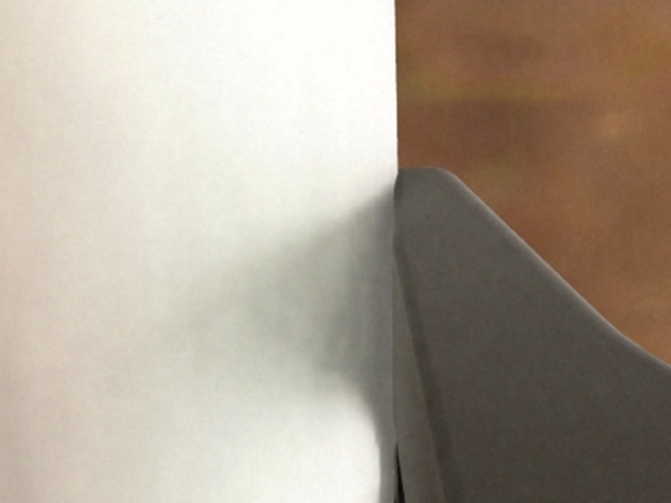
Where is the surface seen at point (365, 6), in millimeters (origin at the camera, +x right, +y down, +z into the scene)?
(1, -12, 79)

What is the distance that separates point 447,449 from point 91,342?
0.031 m

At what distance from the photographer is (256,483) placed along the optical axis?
0.075 meters

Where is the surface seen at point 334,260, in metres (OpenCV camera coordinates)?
(0.000, 0.000, 0.077)

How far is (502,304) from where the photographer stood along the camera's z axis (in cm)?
6.0

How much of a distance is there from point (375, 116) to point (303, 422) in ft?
0.050

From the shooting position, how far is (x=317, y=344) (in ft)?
0.252

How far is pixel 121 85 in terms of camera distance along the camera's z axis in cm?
7.2

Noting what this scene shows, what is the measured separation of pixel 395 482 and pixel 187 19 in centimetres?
2.5

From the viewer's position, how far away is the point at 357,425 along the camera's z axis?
0.079 meters

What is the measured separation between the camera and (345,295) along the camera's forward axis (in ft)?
0.256

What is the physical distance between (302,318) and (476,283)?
0.049 ft

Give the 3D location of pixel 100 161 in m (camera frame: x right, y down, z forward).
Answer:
(-0.010, -0.004, 0.072)

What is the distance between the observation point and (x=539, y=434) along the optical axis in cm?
4.6

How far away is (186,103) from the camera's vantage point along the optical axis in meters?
0.073

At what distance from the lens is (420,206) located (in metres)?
0.077
